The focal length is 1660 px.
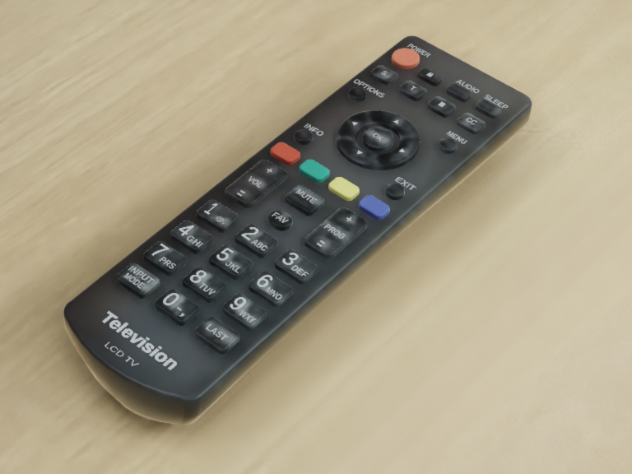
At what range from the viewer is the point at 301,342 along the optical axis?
0.470 m

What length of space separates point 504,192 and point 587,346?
0.064 meters

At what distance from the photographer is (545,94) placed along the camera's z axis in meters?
0.547

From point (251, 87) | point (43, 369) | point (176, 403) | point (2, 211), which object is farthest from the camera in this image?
point (251, 87)

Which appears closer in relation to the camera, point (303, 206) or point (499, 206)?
point (303, 206)

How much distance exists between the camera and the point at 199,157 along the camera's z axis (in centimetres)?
52.1

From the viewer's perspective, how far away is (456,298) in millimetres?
484

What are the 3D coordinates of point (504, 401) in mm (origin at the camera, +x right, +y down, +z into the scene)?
(52, 45, 458)

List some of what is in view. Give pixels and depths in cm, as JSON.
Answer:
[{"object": "black remote control", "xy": [254, 256], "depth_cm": 45.8}]

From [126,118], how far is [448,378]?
0.143m

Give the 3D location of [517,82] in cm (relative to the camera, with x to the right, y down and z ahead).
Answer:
(6.7, -5.1, 55.0)

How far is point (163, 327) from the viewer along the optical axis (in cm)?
44.0

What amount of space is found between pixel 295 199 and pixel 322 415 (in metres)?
0.063

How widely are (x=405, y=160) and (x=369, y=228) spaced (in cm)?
2.9

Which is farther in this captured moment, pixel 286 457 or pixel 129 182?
pixel 129 182

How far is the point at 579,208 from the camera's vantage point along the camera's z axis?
1.674 feet

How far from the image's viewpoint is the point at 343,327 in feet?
1.557

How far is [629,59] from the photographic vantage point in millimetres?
560
